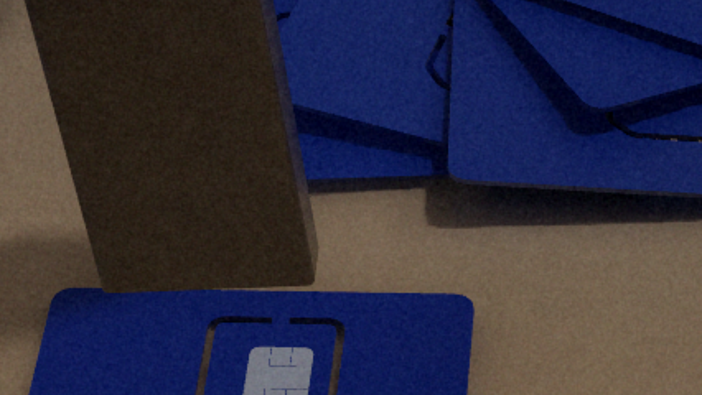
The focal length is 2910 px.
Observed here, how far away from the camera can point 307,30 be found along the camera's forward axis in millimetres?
411

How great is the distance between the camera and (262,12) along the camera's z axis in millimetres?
288

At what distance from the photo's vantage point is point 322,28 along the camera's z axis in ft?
1.349

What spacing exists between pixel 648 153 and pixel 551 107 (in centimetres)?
1.6

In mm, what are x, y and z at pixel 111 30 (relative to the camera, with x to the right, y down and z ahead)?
(-24, -17, 291)

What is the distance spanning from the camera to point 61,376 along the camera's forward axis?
1.217 feet

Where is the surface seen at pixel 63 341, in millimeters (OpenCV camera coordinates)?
(-37, 19, 375)

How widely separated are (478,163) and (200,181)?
9.0 centimetres

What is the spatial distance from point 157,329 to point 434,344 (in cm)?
3.6

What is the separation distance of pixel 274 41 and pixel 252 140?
0.038 feet

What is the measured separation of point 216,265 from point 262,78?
0.093 ft

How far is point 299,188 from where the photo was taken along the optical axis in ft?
1.004

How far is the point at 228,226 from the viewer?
30.9cm

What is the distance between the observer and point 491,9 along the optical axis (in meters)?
0.412

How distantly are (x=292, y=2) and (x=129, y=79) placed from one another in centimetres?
12.7

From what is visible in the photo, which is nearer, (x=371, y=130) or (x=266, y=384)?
(x=266, y=384)

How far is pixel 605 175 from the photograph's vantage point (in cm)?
38.7

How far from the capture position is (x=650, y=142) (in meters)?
0.392

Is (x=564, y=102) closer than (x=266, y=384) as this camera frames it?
No

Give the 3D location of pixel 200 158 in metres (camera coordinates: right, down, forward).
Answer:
(-0.016, -0.004, 0.302)
